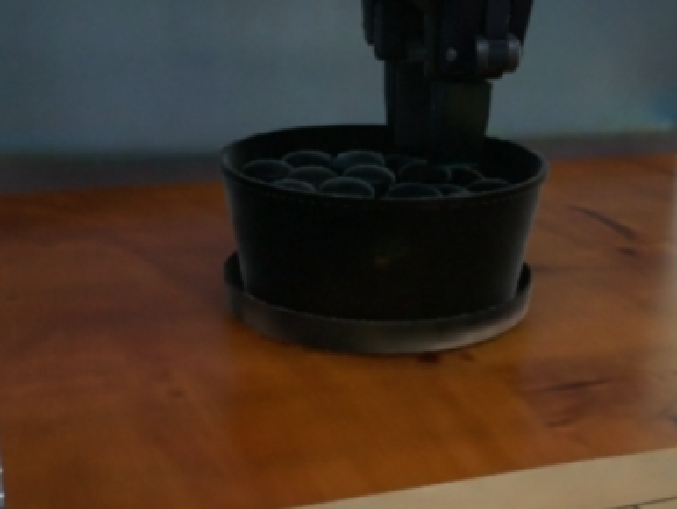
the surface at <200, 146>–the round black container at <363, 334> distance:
26.2cm
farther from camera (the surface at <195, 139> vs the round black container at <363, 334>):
the surface at <195, 139>
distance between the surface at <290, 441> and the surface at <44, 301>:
15.7cm
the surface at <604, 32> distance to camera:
69.4cm
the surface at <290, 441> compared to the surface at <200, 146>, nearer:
the surface at <290, 441>
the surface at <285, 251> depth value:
40.8cm
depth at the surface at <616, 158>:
71.8cm
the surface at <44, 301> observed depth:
46.1cm
